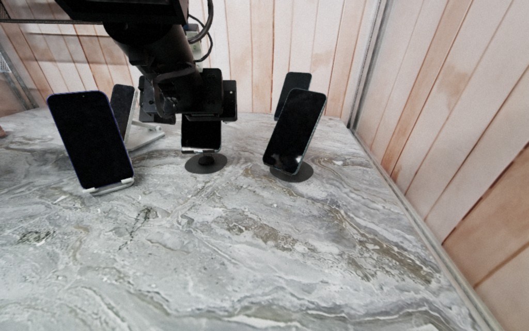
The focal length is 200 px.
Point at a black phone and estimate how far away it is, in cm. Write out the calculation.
Pixel: (283, 144)
Edges: (278, 169), (310, 91)
Size in pixels = sqrt((310 - 278)^2 + (169 - 91)^2) = 84 px
Real size ≈ 14.6 cm
Distance from the camera = focal length * real size / size in pixels = 200 * 14.6 / 84 = 34.8 cm
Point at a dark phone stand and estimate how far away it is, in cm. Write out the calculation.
Pixel: (217, 160)
Edges: (186, 162), (227, 162)
Size in pixels = 227 - 186 = 41 px
Real size ≈ 8.5 cm
Distance from the camera = focal length * real size / size in pixels = 200 * 8.5 / 41 = 41.5 cm
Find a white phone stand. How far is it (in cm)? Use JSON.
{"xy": [140, 139], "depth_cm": 48.8}
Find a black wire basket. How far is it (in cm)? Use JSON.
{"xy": [34, 20], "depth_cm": 48.5}
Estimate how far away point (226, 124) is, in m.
0.604
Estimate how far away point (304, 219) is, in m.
0.290
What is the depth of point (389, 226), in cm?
28.0
